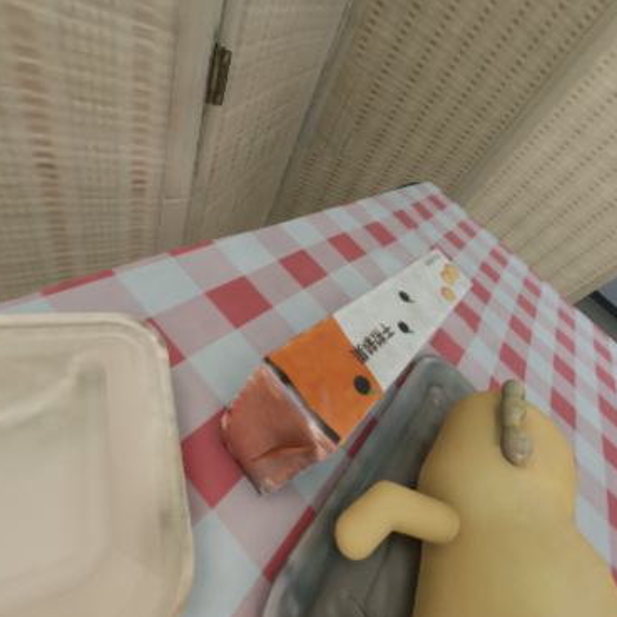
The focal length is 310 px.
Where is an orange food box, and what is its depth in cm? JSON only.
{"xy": [318, 385], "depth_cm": 14.1}
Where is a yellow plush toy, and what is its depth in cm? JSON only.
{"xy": [499, 524], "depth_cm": 16.0}
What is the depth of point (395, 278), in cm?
23.1
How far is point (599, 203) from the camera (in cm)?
82.5
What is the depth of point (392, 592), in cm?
18.7
